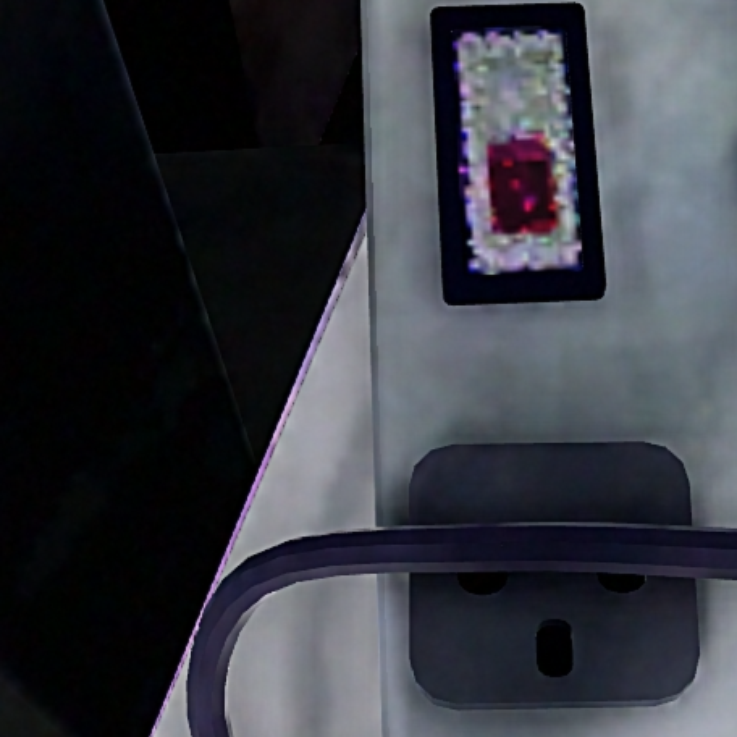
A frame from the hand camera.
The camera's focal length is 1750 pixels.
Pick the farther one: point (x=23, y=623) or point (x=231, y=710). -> point (x=23, y=623)
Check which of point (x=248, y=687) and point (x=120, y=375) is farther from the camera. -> point (x=120, y=375)
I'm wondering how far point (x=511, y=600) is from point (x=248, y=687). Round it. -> 0.09m
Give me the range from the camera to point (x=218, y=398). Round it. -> 0.66m
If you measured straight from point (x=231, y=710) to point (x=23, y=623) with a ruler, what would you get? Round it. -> 0.24m
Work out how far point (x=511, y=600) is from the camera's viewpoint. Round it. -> 0.23m
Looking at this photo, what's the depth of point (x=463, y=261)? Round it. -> 0.26m
